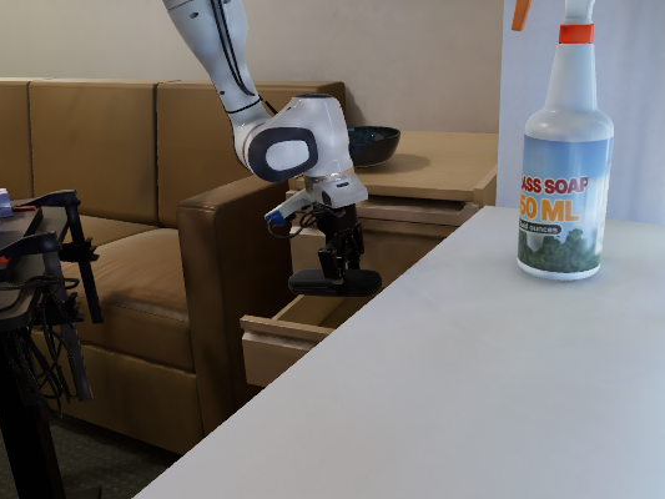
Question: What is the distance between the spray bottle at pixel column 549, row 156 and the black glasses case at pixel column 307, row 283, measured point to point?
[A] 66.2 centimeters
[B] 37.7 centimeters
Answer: A

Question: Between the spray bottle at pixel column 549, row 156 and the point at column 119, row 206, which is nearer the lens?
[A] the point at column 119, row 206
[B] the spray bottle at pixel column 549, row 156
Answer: B

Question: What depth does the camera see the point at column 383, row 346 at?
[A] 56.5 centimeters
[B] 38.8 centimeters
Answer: A

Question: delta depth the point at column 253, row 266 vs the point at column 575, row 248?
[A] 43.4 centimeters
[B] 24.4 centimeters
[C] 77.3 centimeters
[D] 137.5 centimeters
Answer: C

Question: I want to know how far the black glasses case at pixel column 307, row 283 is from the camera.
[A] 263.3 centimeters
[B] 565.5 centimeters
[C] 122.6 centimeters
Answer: C

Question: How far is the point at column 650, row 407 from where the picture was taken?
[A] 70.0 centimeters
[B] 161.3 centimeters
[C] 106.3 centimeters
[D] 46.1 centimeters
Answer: D

